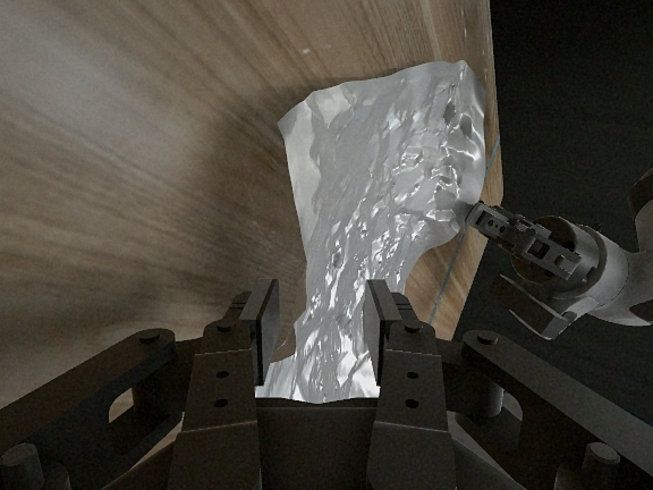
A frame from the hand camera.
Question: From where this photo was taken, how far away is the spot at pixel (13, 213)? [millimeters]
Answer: about 112 millimeters

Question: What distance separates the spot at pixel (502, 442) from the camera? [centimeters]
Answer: about 9.8 centimeters

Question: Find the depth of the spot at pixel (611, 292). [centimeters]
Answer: about 43.9 centimeters

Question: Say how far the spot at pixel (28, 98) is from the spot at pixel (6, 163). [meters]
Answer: about 0.018 meters

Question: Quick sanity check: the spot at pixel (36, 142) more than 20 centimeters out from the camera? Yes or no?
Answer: no

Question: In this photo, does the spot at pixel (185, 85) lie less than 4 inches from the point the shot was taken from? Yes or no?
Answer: no

